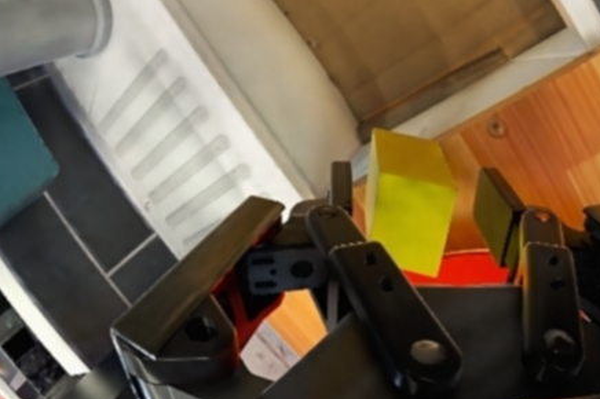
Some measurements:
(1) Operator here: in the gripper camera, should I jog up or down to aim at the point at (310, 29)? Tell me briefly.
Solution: Nudge it up.
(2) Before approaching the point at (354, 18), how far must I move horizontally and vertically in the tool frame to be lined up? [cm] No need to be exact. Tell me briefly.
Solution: Move 2 centimeters to the left and 5 centimeters up.
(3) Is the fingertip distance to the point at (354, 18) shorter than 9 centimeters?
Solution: no
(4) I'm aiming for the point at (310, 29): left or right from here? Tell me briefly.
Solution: It's left for the point at (310, 29).
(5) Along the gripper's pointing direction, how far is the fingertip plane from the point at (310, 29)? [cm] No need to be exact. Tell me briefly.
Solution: 15 centimeters.
